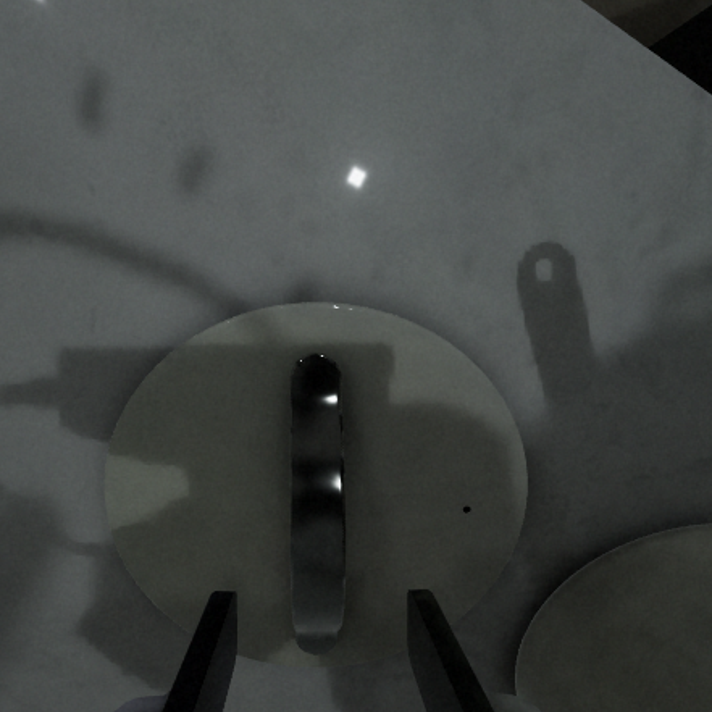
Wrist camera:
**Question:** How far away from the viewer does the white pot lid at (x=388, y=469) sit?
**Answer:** About 14.9 cm from the camera.

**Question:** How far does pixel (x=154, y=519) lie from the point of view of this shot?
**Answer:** 13.6 cm from the camera.

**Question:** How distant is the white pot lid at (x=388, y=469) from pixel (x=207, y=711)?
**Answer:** Around 9.8 cm.

